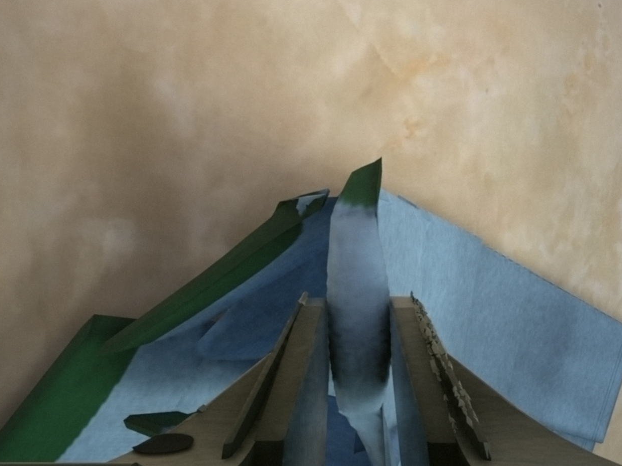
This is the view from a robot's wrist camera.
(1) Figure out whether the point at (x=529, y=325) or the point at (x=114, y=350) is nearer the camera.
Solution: It looks like the point at (x=114, y=350) is nearer.
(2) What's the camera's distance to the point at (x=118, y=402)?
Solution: Roughly 23.1 centimeters from the viewpoint.
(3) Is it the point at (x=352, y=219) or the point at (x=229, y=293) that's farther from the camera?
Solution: The point at (x=229, y=293) lies farther out.
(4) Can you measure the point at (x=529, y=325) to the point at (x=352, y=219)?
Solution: Looks like 29.9 centimeters.
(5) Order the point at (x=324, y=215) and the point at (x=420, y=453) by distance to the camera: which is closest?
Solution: Looks like the point at (x=420, y=453).
